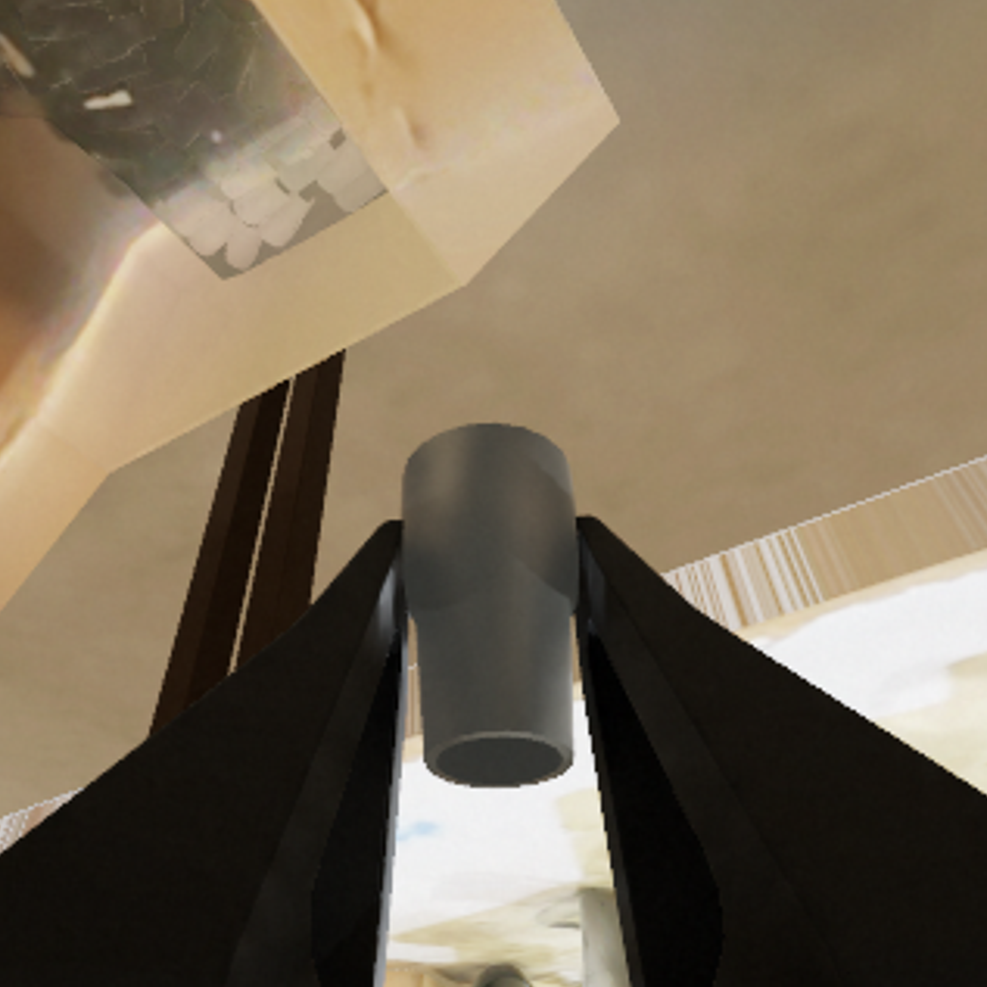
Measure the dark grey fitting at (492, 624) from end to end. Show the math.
Actual size ≈ 4.7 cm
Edge pixels: (483, 423), (501, 787)
Size in pixels = √((501 - 483)² + (787 - 423)²) = 364 px
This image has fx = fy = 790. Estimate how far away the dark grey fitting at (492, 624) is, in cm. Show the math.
Distance from the camera = focal length · actual size / size in pixels = 790 · 4.7 / 364 = 10.2 cm
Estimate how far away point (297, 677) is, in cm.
6.9
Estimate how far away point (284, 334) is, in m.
0.500
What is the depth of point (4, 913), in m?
0.044
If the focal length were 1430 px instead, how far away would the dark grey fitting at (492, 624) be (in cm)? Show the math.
Distance from the camera = focal length · actual size / size in pixels = 1430 · 4.7 / 364 = 18.5 cm
